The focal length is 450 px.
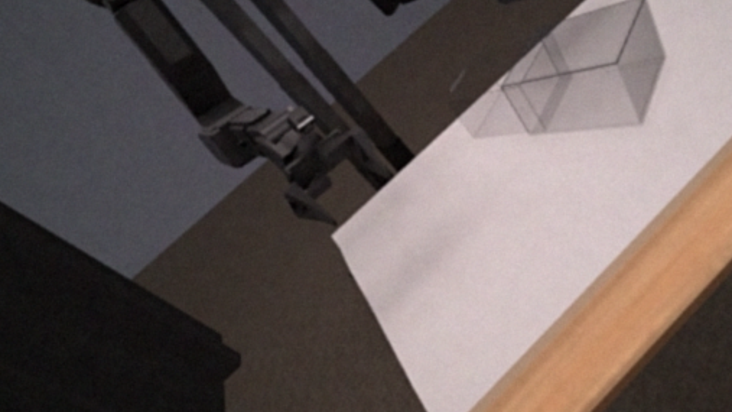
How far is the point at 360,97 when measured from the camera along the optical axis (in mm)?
1250

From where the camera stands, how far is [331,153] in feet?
2.132

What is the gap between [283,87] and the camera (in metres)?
1.198

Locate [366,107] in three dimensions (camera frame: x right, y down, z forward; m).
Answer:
(0.002, -0.279, 1.265)

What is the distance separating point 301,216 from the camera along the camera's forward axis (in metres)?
0.664

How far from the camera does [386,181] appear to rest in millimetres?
1338

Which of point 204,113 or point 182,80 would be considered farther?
point 204,113

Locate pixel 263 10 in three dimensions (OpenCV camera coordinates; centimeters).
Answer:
(-25.1, -48.7, 113.9)

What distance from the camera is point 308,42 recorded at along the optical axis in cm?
115.6

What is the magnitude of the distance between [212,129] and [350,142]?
325 millimetres

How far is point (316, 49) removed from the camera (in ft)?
3.840

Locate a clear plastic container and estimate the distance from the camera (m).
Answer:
[478, 91], 0.824 m

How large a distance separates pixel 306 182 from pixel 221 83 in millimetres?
418

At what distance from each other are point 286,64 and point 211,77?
0.777 feet

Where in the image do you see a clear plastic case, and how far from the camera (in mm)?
[578,57], 569 mm

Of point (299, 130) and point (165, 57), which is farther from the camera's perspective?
point (165, 57)

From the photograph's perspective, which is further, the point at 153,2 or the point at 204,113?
the point at 204,113

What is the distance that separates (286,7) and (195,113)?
36.1cm

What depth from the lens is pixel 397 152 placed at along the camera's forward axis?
133.9 cm
